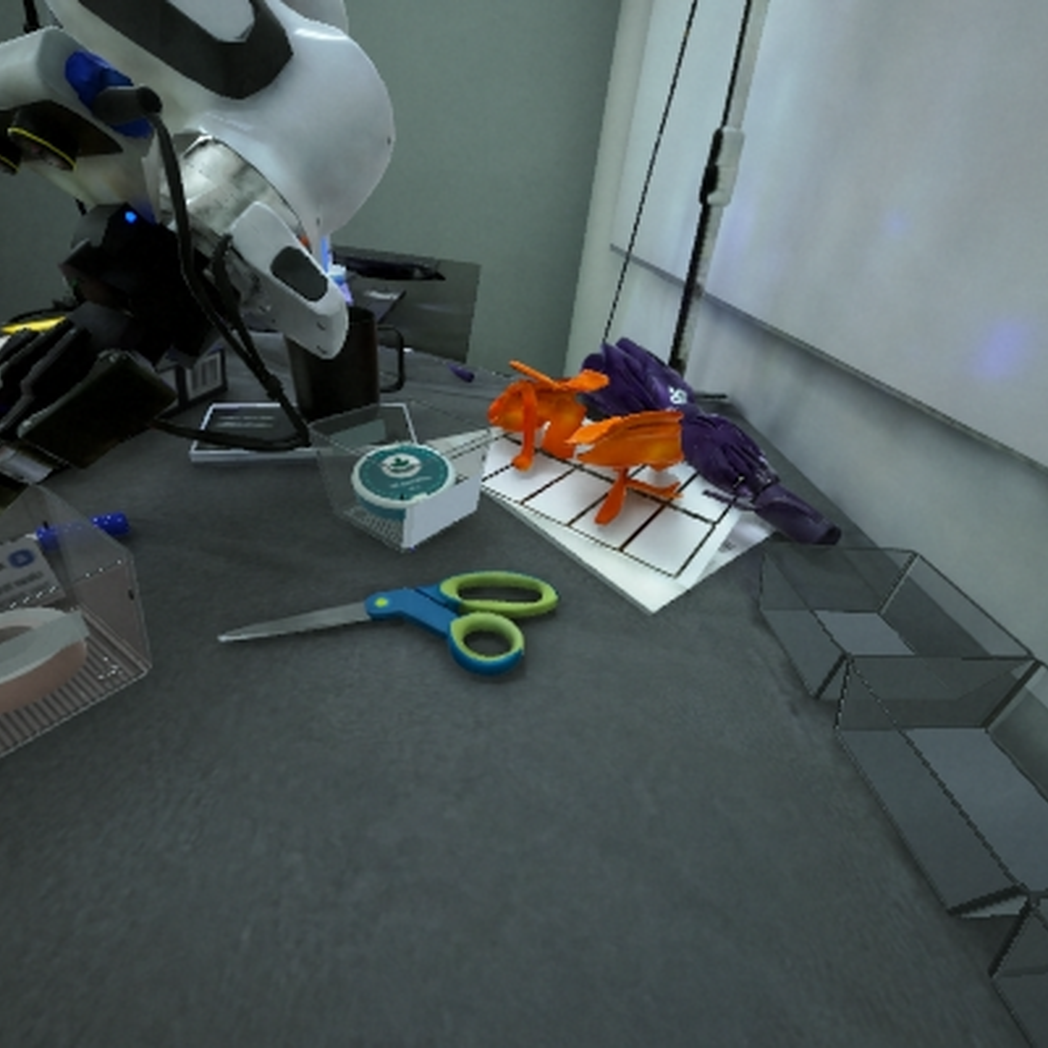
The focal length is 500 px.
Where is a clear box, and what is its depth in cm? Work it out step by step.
Position in the image: (446, 496)
Edges: (330, 495), (489, 450)
Size in the image = √((489 - 330)² + (495 - 450)²) = 165 px
Physical size ≈ 12.7 cm
Depth = focal length · physical size / size in the image = 500 · 12.7 / 165 = 38.5 cm
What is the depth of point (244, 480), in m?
0.430
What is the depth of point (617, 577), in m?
0.383
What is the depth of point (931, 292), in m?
0.437
